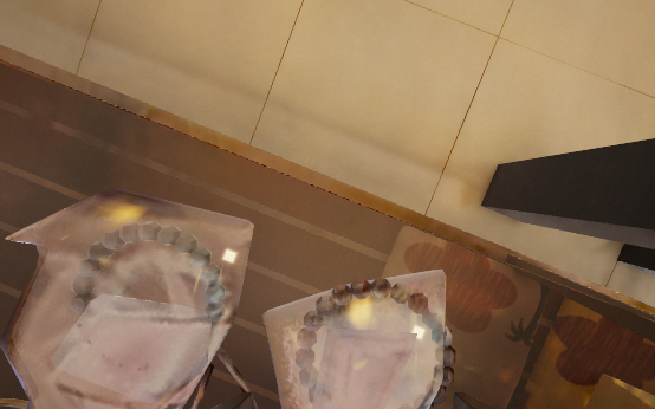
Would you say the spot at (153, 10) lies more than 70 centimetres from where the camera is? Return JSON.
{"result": true}
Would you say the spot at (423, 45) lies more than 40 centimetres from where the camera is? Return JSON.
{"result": true}
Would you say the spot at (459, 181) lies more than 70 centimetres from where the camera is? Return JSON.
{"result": true}
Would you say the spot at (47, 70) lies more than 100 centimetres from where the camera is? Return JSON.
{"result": false}
